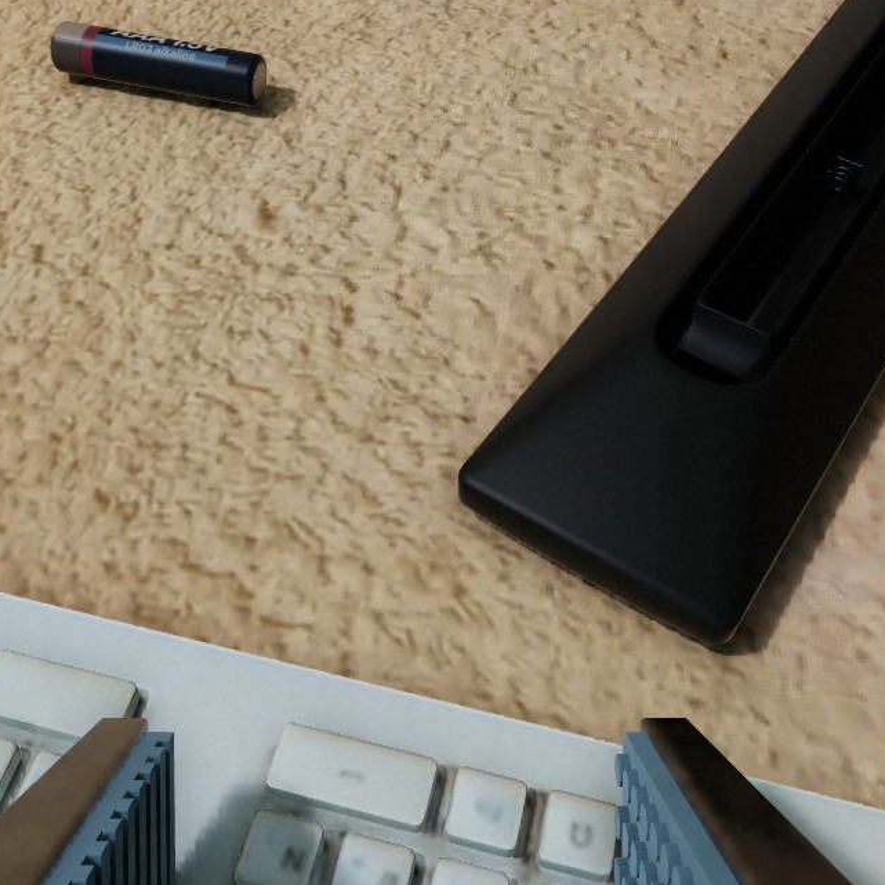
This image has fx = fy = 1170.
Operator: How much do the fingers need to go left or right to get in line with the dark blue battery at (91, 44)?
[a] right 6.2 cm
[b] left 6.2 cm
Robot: b
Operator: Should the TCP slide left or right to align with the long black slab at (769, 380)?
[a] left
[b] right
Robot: b
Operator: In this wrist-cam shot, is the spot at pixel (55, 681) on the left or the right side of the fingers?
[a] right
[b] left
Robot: b
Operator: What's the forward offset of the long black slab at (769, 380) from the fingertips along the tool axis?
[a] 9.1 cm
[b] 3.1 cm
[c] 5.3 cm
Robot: c
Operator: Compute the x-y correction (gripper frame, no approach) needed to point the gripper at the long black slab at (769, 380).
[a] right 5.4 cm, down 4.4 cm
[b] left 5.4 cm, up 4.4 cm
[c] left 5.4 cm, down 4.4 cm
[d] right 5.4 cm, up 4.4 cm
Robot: d
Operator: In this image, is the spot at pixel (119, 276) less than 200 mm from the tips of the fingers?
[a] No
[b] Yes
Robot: b
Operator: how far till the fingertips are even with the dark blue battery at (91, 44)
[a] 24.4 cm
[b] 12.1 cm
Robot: b
